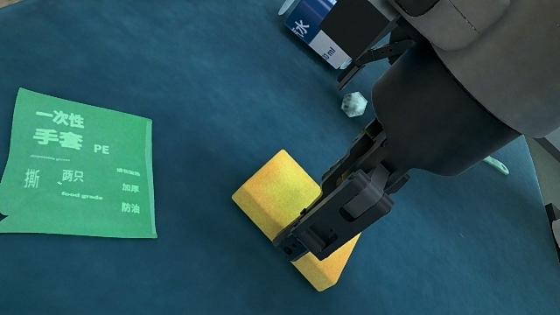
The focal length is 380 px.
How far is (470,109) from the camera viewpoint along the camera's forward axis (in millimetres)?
181

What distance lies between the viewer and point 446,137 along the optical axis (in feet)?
0.63

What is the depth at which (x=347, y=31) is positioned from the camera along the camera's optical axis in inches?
7.24

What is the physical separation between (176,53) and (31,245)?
8.31 inches

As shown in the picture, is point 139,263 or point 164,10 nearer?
point 139,263

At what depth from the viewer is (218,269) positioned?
0.844ft

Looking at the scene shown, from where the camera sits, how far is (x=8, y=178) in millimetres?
213

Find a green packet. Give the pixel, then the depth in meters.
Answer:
(56, 139), 0.239 meters

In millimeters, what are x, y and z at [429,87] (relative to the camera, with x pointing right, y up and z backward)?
(73, 35, -190)

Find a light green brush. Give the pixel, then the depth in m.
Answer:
[494,164], 0.657 m

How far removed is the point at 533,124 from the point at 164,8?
13.33 inches

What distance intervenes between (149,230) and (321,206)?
0.11m

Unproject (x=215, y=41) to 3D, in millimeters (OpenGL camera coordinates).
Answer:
(-67, 121, -402)

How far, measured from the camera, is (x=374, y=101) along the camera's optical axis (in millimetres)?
218

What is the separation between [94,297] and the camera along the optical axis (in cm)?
20.7

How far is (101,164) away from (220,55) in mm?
189

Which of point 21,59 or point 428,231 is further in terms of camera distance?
point 428,231

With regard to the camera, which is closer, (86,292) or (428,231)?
(86,292)

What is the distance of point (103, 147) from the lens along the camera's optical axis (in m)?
0.26
